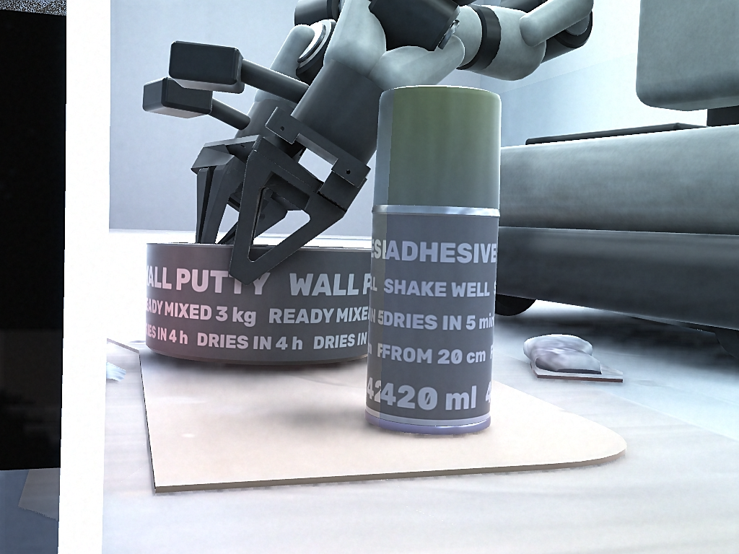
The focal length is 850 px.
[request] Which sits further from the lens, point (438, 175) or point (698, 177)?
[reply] Point (698, 177).
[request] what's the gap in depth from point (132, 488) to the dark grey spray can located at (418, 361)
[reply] 80 mm.
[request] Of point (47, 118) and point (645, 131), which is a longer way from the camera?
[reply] Point (645, 131).
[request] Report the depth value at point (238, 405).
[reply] 457 mm.
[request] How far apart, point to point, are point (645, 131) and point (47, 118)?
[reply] 544 mm.
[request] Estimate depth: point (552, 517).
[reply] 307 mm.
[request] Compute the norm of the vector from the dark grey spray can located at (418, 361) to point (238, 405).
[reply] 113 mm.
